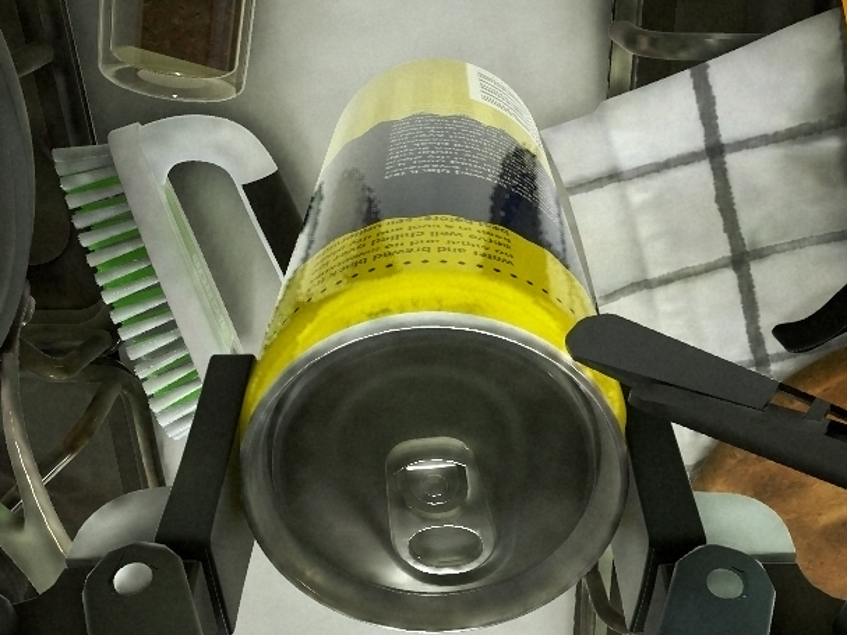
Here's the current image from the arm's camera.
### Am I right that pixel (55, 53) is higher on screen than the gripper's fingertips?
yes

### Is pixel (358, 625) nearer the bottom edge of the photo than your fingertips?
yes

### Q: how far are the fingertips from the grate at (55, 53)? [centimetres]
20.5 cm

